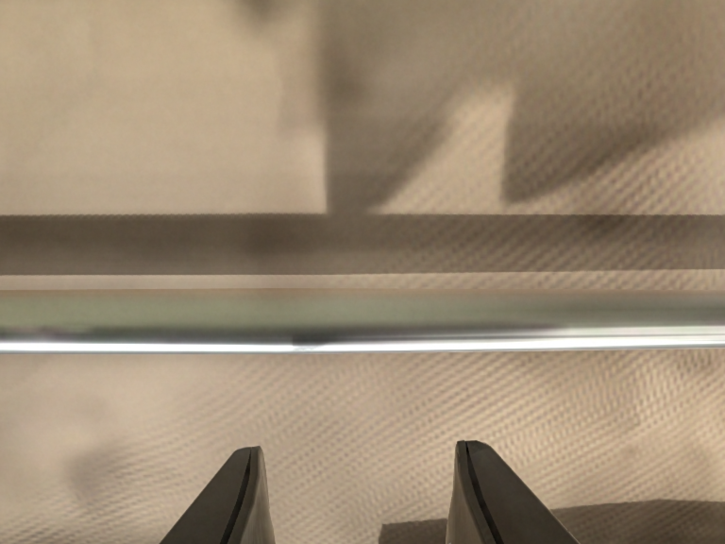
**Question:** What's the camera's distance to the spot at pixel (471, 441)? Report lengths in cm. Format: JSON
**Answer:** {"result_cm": 9.7}

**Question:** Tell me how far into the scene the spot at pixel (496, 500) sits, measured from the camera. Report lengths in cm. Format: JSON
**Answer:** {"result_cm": 8.1}

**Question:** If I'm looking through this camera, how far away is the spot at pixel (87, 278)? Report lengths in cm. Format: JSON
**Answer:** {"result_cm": 13.1}

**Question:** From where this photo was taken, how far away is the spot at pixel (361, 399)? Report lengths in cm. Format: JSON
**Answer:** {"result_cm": 14.8}

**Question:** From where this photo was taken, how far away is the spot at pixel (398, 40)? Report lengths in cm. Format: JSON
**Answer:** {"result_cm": 11.5}

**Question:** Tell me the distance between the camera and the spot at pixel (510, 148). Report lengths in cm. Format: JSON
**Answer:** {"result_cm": 12.4}

